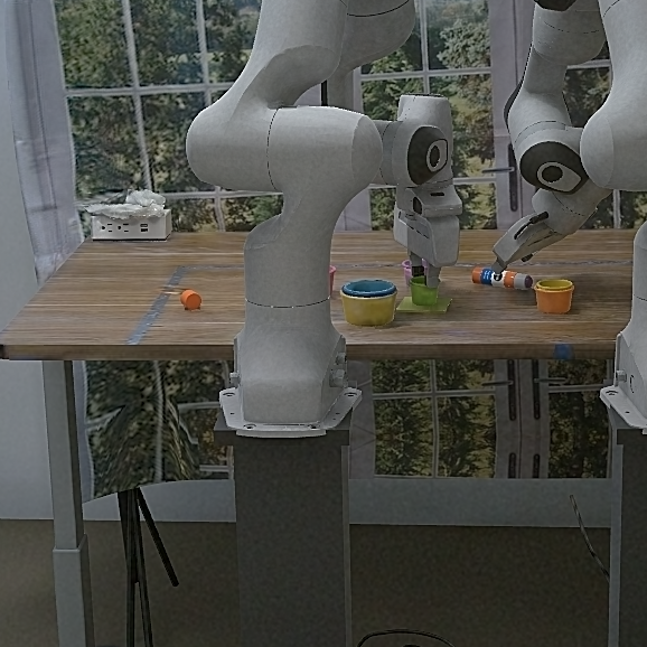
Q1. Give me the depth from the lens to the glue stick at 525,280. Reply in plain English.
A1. Roughly 2.94 meters.

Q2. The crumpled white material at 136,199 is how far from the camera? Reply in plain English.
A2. Around 3.35 meters.

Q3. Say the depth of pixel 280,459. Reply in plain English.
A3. The depth is 2.35 meters.

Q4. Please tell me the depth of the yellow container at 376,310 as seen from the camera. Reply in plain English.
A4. 2.75 meters or so.

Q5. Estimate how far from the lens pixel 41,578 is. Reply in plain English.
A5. It's about 4.04 meters away.

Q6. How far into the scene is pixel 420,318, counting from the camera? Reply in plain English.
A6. Estimated at 2.81 meters.

